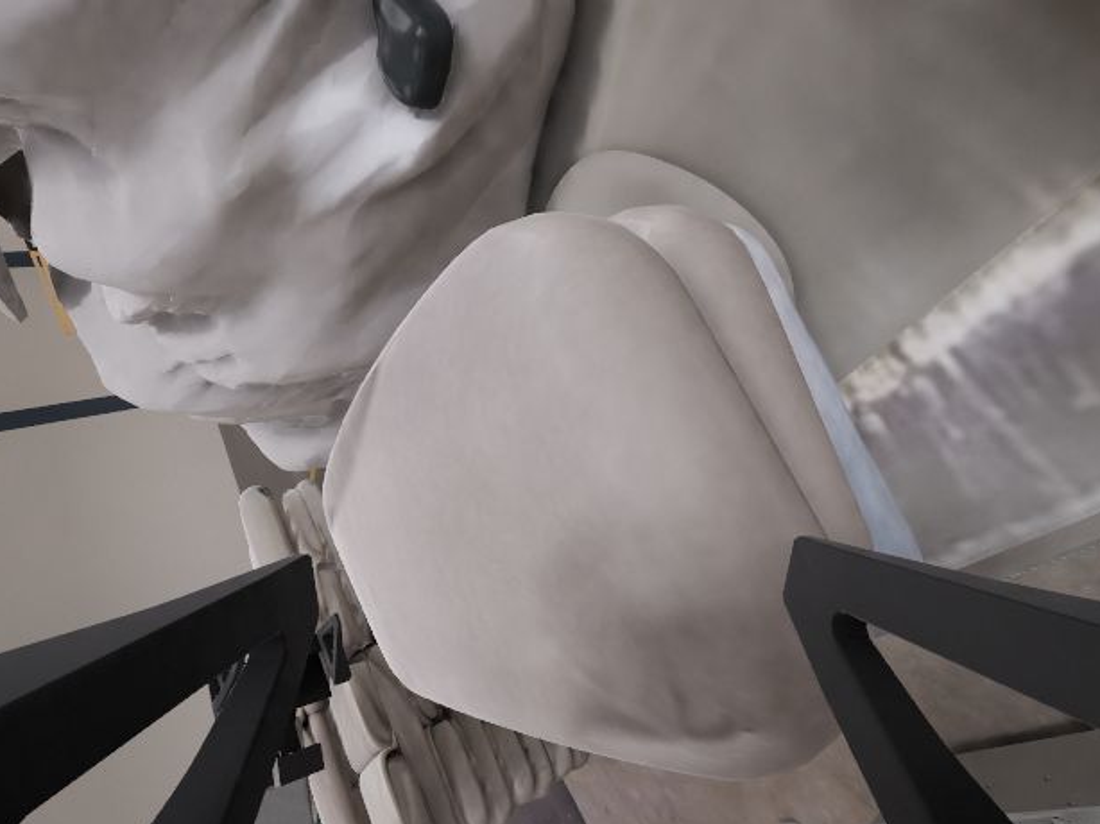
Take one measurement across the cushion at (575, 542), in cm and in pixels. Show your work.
Real size ≈ 19.6 cm
Endpoints: (430, 286), (708, 777)
Size in the image = √((708 - 430)² + (777 - 286)²) = 564 px
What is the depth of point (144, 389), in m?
0.38
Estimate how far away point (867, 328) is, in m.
0.25
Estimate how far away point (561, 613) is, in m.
0.20
